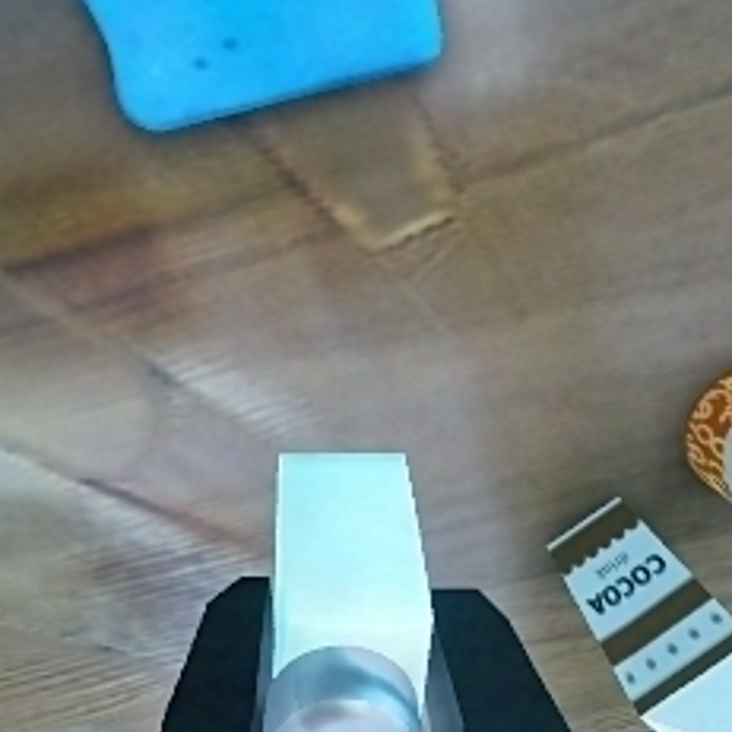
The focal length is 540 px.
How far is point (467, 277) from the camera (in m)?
0.210
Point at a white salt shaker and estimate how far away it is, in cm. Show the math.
Position in the image: (366, 594)
Edges: (275, 580), (427, 583)
Apparent span = √((427 − 275)² + (583 − 580)²) = 152 px
True span ≈ 3.0 cm
Distance from the camera = focal length × true span / apparent span = 540 × 3.0 / 152 = 10.7 cm
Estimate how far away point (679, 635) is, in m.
0.175
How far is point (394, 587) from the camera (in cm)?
10.6
